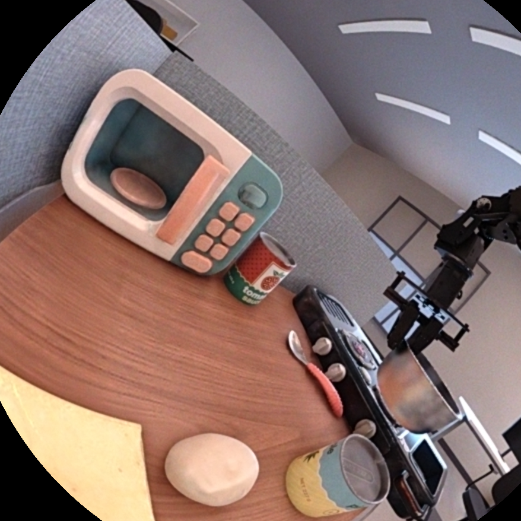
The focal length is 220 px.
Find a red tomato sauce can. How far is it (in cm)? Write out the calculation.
Location: (249, 266)
Edge pixels: (238, 258), (272, 289)
Size in the image = √((272 − 238)² + (289 − 258)²) = 46 px
Actual size ≈ 6.2 cm
Depth = focal length × actual size / size in the image = 220 × 6.2 / 46 = 29.7 cm
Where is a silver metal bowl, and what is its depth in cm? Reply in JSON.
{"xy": [428, 397], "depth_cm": 13.1}
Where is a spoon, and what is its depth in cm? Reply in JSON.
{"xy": [295, 349], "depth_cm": 29.0}
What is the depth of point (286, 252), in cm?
32.5
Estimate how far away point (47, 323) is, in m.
0.076
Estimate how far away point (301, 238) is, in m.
0.402
